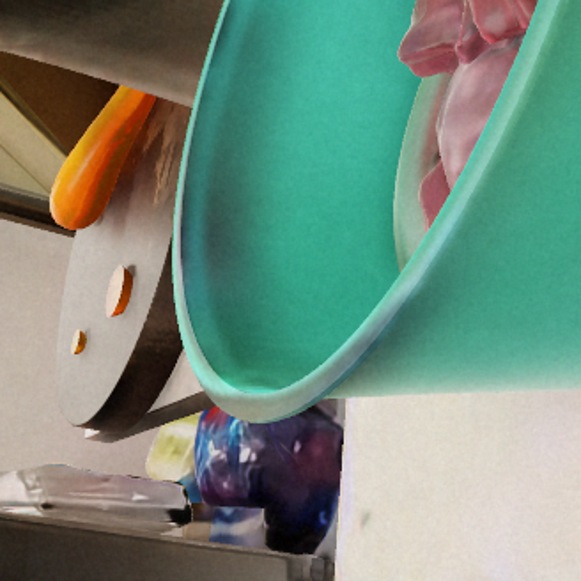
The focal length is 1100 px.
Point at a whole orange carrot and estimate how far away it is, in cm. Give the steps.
Location: (98, 176)
Opposite edges: (76, 146), (120, 166)
Apparent size = sqrt((120 - 76)^2 + (166 - 146)^2) = 48 px
Actual size ≈ 4.4 cm
Depth = focal length * actual size / apparent size = 1100 * 4.4 / 48 = 100.8 cm
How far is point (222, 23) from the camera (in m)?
0.394
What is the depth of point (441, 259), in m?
0.218
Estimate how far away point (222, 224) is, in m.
0.385
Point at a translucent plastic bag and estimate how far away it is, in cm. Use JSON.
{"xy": [73, 496], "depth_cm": 182.9}
